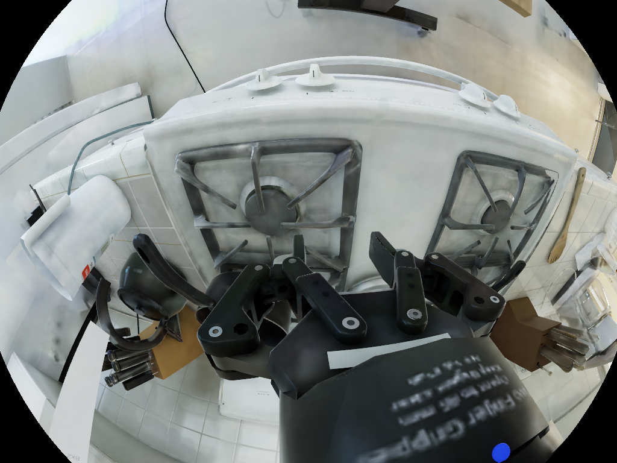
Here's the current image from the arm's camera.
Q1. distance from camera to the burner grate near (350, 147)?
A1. 26.4 centimeters

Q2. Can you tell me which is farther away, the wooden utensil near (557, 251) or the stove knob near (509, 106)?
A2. The wooden utensil

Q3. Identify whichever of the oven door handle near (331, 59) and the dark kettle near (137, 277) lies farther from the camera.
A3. The dark kettle

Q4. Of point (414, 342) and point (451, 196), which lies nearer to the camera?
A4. Point (414, 342)

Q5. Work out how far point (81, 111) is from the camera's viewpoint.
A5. 52.9 centimeters

